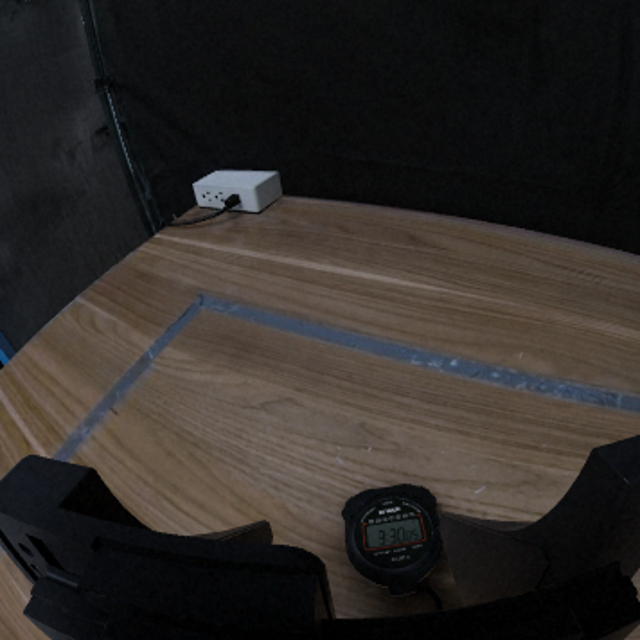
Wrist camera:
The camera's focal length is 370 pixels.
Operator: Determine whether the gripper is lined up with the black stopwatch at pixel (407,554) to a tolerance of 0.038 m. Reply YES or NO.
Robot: NO
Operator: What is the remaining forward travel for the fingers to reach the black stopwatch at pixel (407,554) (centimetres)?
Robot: The black stopwatch at pixel (407,554): 2.2 cm.
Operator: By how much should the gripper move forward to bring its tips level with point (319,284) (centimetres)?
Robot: Looks like 28.9 cm.
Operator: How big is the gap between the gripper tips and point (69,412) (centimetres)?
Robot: That's about 31.5 cm.
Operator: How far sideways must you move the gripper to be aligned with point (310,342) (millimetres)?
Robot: Approximately 37 mm left.
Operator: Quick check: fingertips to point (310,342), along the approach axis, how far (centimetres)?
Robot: Estimated 21.0 cm.
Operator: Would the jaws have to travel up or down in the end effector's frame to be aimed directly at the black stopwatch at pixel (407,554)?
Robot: It's down in the gripper's frame.
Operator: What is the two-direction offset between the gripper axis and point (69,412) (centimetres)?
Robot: You'd move 27.8 cm left and 5.2 cm down.
